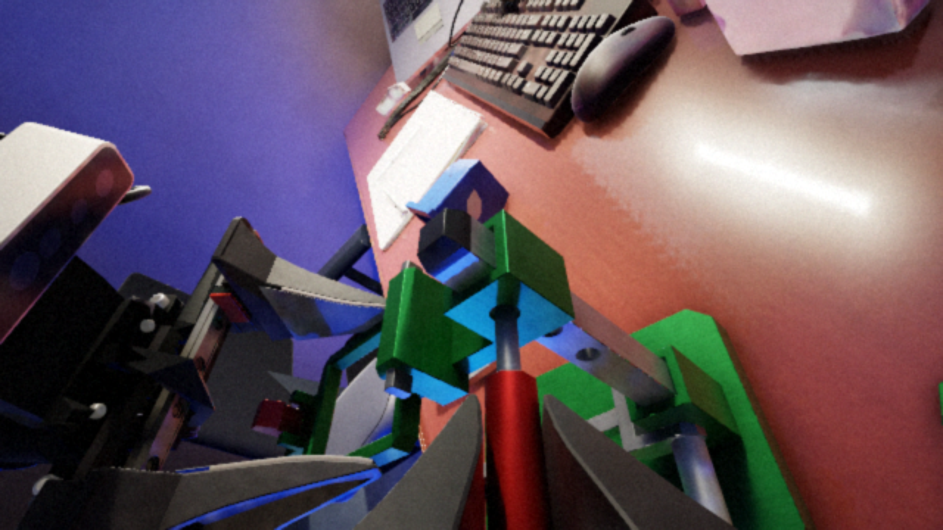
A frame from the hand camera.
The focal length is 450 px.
the metal bar located at (575,340) left/right from fingers - 2cm to the right
required lateral move for the black mouse located at (618,62) - right
up/down move to align with the black mouse located at (618,62) (tool frame) - 12cm up
the black mouse located at (618,62) forward offset from the jaw tips along the tool axis - 31cm
the metal bar located at (575,340) range from camera - 14cm
